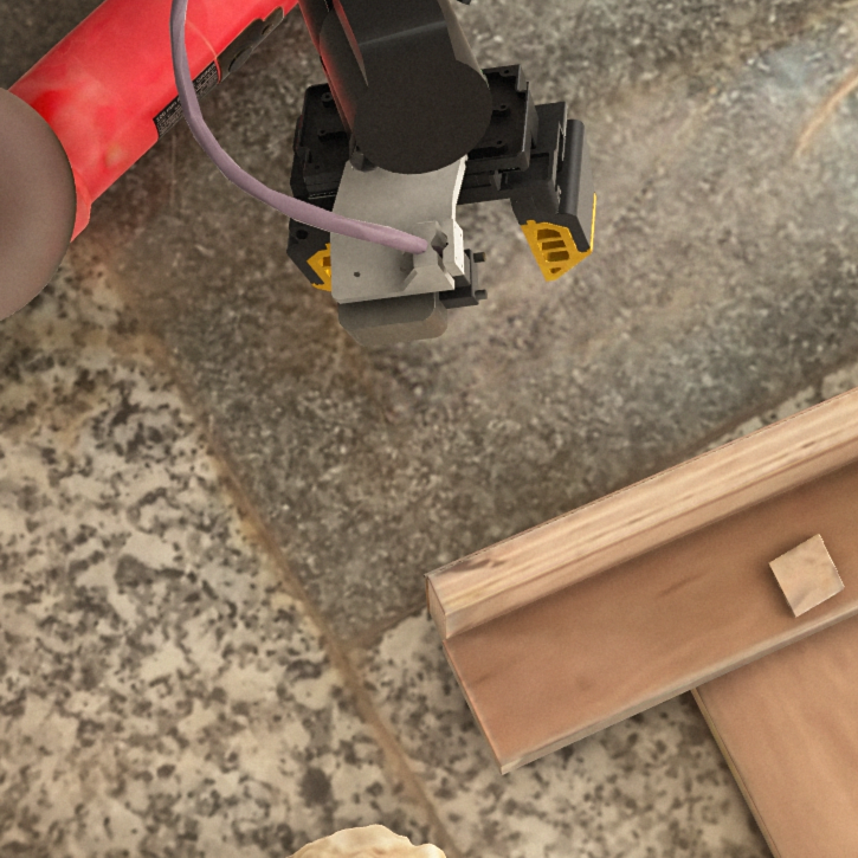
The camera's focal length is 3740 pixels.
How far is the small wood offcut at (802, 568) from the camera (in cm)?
177.8
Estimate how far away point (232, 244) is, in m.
1.85
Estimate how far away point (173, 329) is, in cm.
183.5
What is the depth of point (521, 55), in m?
1.88
